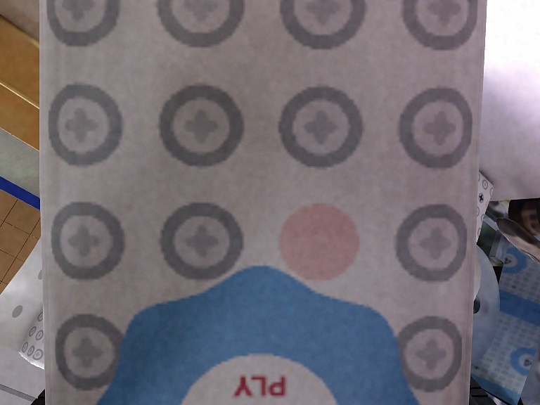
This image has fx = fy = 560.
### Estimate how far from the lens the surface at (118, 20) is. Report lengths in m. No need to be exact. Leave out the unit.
0.10

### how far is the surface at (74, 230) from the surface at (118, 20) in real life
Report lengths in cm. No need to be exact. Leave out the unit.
4

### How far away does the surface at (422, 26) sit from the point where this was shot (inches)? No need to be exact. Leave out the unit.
4

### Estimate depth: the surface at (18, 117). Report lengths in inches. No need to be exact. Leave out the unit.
50

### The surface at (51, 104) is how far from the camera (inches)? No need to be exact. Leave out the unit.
4

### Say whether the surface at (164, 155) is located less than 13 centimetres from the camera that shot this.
Yes.

